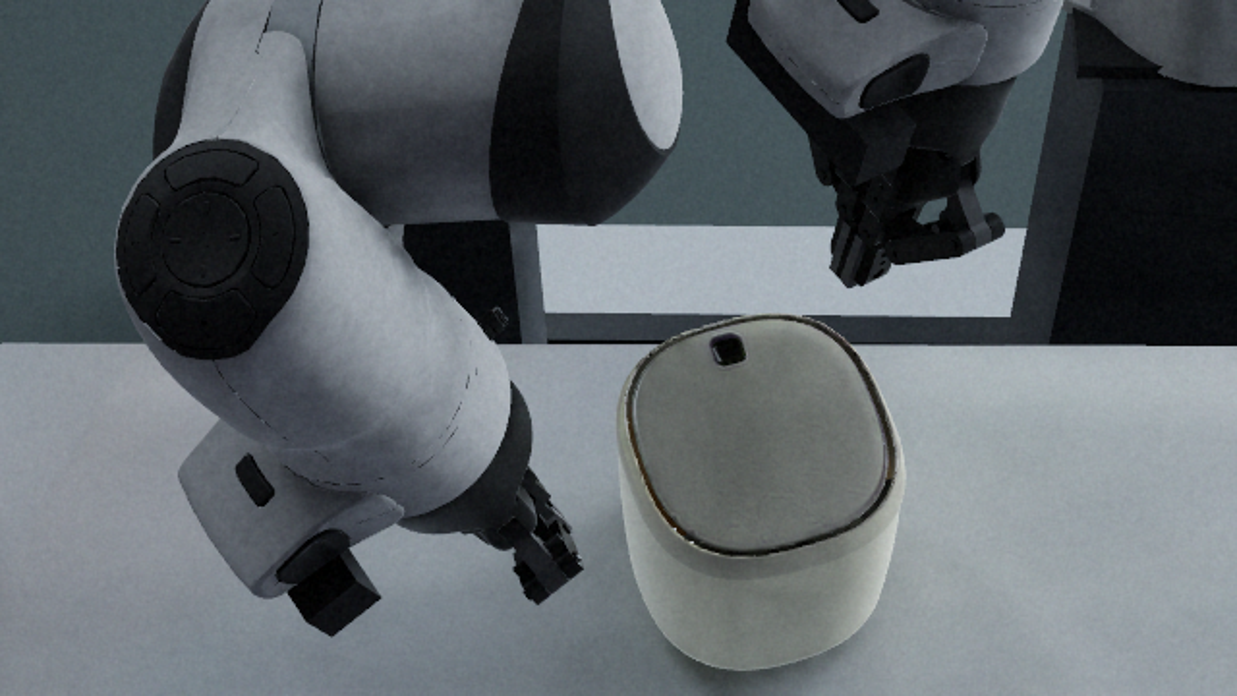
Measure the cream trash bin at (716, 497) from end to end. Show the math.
Physical size: about 17.3 cm
Edges: (739, 317), (788, 663)
Size in the image = sqrt((788 - 739)^2 + (663 - 317)^2) = 349 px
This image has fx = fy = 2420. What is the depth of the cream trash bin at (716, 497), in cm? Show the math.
Distance from the camera = focal length * physical size / size in the image = 2420 * 17.3 / 349 = 120.0 cm
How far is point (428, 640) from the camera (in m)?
1.232
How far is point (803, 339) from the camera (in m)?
1.168
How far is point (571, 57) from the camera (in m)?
0.802
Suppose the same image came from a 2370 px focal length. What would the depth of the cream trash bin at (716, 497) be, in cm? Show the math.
Distance from the camera = focal length * physical size / size in the image = 2370 * 17.3 / 349 = 117.5 cm
